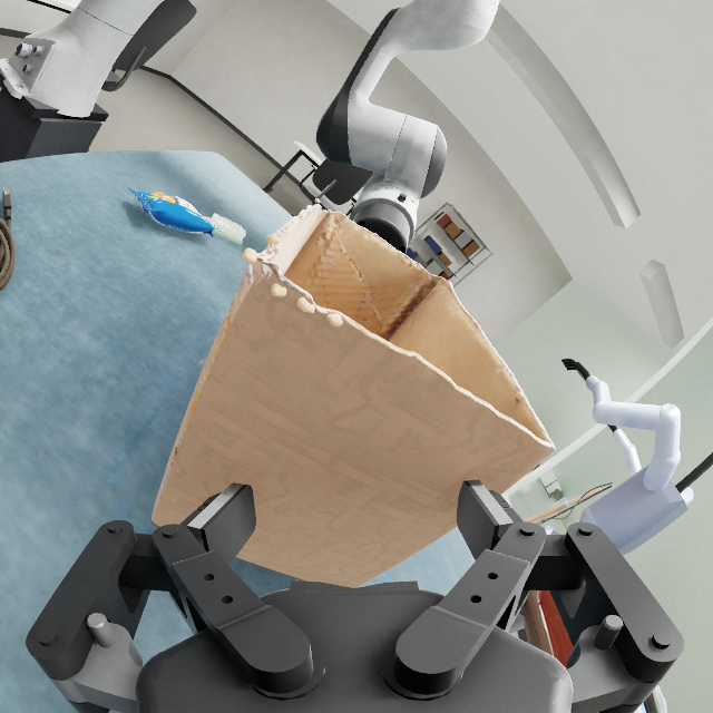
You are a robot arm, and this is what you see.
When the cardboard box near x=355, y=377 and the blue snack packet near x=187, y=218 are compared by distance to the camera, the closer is the cardboard box.
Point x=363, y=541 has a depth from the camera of 15.3 cm.
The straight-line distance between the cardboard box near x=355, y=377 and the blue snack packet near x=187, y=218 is 35.5 cm.
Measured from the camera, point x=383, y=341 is 10.2 cm away.
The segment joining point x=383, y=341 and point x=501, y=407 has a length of 10.0 cm.
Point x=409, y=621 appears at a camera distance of 6.1 cm.
